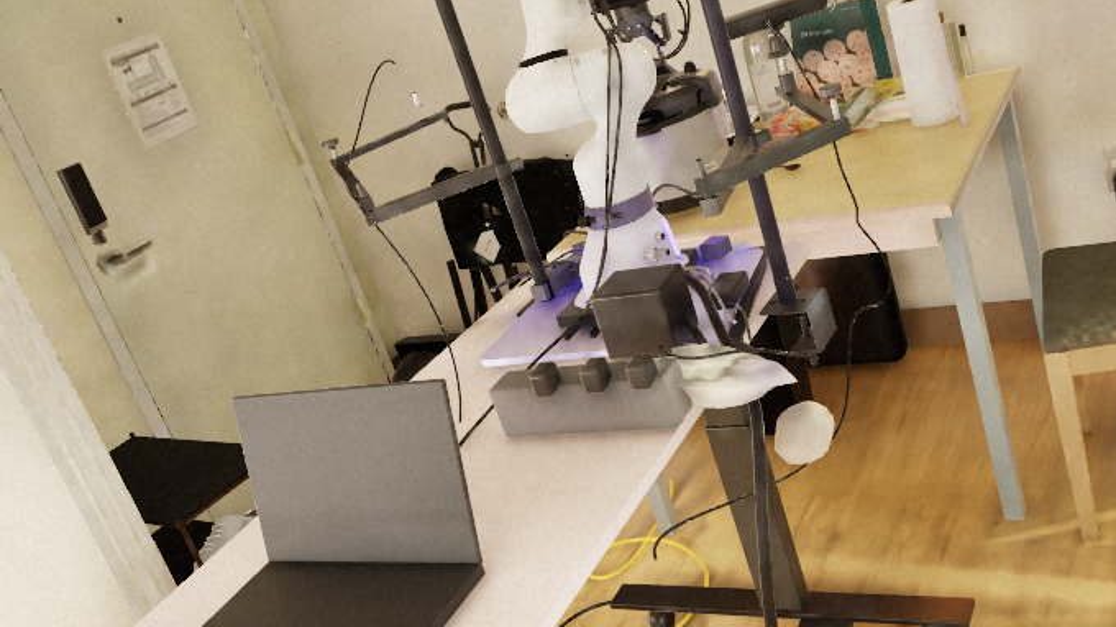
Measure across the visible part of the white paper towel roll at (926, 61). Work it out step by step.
True span ≈ 10.4 cm
Opposite edges: (901, 68), (948, 57)
Span in pixels = √((948 - 901)² + (68 - 57)²) = 48 px
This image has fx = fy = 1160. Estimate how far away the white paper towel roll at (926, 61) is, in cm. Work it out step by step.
Distance from the camera = focal length · true span / span in pixels = 1160 · 10.4 / 48 = 251.3 cm
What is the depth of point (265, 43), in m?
3.807
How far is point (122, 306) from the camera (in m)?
3.238
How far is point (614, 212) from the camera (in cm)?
194.8
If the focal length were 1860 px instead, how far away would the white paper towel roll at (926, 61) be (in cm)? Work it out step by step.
Distance from the camera = focal length · true span / span in pixels = 1860 · 10.4 / 48 = 403.0 cm
